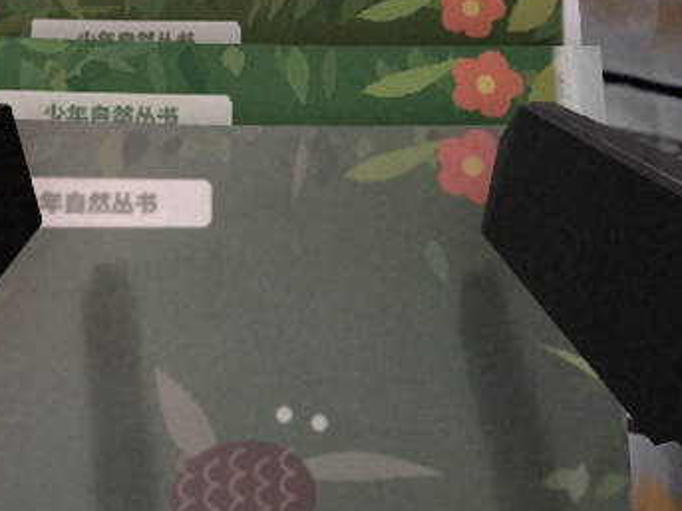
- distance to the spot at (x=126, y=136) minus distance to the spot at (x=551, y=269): 2.5cm.
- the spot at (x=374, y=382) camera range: 11.3cm.
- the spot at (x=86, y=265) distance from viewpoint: 9.3cm.
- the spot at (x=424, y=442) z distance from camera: 11.5cm.
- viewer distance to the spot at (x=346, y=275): 11.0cm.
